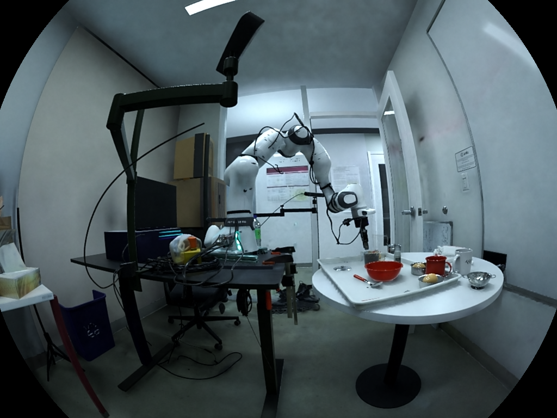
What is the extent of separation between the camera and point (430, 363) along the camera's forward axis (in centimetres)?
77.4

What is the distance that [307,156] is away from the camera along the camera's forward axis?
0.999m

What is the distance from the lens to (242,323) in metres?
1.726

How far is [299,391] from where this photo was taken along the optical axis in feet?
2.685

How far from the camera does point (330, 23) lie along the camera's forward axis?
126.8 centimetres

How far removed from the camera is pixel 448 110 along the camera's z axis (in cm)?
100.3

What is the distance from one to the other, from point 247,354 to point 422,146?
2269 mm

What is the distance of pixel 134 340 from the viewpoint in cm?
84.8

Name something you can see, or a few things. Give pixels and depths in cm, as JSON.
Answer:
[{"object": "red mug", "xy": [435, 263], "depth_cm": 56.5}, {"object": "red bowl", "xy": [379, 271], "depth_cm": 66.2}, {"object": "steel colander", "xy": [475, 281], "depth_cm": 39.8}]

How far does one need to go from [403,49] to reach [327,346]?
2772mm

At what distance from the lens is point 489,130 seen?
643 mm

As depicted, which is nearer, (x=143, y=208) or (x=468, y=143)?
(x=143, y=208)

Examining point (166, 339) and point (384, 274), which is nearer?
point (384, 274)

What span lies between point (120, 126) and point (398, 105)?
175.0 centimetres

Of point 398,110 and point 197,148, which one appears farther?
point 197,148

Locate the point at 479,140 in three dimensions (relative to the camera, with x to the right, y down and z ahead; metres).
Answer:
(1.219, -0.414, 0.754)

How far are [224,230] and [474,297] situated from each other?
0.931 m

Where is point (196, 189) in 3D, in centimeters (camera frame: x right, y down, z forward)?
(-86.5, -20.8, 201.6)
